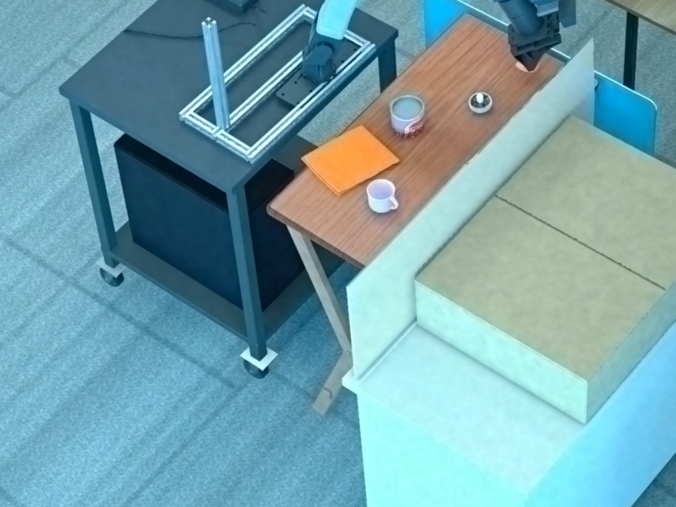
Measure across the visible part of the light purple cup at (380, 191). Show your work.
Physical size ≈ 6.3 cm
Edges: (378, 179), (385, 212)
Size in the image = √((385 − 378)² + (212 − 179)²) = 34 px
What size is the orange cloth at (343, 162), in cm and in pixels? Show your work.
Physical size ≈ 14.4 cm
Edges: (318, 177), (380, 142)
Size in the image = √((380 − 318)² + (177 − 142)²) = 71 px
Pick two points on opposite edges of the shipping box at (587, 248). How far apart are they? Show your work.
Physical size ≈ 52.0 cm
Edges: (487, 365), (662, 162)
Size in the image = √((662 − 487)² + (365 − 162)²) = 268 px
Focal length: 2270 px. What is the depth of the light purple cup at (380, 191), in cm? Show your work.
Distance = focal length × physical size ÷ size in the image = 2270 × 6.3 ÷ 34 = 420.6 cm
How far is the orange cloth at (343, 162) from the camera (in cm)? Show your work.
Distance = focal length × physical size ÷ size in the image = 2270 × 14.4 ÷ 71 = 460.4 cm
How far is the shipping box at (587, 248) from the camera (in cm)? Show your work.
Distance = focal length × physical size ÷ size in the image = 2270 × 52.0 ÷ 268 = 440.4 cm
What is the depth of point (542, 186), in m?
4.269
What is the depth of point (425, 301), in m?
4.172
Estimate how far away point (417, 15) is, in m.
5.599
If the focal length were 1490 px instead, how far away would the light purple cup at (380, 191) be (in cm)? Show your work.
Distance = focal length × physical size ÷ size in the image = 1490 × 6.3 ÷ 34 = 276.1 cm
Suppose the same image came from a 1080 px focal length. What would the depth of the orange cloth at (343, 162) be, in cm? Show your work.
Distance = focal length × physical size ÷ size in the image = 1080 × 14.4 ÷ 71 = 219.0 cm
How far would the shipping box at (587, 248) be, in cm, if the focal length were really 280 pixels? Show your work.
Distance = focal length × physical size ÷ size in the image = 280 × 52.0 ÷ 268 = 54.3 cm
